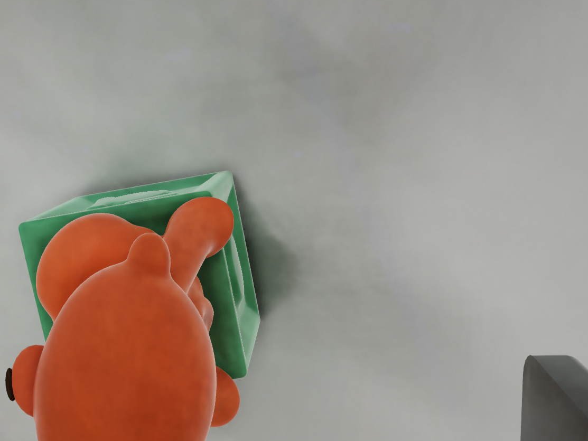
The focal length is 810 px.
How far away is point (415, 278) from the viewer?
276mm

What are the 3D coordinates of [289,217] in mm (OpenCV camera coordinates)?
(-1, -1, 273)

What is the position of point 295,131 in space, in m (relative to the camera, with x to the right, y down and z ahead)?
(0.001, -0.030, 0.268)

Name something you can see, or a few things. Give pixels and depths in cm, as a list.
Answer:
- orange toy [86, 380]: 14.7 cm

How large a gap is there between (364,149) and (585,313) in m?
0.095

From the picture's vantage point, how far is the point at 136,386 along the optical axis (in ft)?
0.484

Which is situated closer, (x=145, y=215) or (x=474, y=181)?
(x=145, y=215)

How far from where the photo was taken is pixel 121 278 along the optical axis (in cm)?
15.9

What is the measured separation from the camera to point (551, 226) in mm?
272

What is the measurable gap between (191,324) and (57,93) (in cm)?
13.7

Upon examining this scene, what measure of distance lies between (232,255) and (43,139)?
81 millimetres

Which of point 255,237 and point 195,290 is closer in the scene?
point 195,290

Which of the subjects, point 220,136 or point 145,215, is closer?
point 145,215

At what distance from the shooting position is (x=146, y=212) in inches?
8.63

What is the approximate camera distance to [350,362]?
28.2 cm

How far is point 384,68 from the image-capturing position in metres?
0.264

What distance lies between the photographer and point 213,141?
0.884 ft

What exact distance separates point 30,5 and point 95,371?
15.9cm
